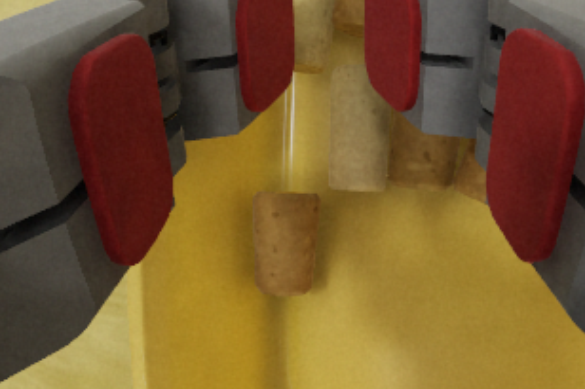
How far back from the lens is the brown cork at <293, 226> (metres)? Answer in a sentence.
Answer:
The range from the camera to the brown cork at <293, 226> is 0.153 m.
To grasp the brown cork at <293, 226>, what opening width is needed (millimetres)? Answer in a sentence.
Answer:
Width-wise, the brown cork at <293, 226> comes in at 20 mm.
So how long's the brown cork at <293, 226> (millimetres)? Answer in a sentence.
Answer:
Taking its longest dimension, the brown cork at <293, 226> measures about 34 mm.
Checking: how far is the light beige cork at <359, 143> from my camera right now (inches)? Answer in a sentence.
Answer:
Relative to the camera, the light beige cork at <359, 143> sits at a depth of 6.0 in.
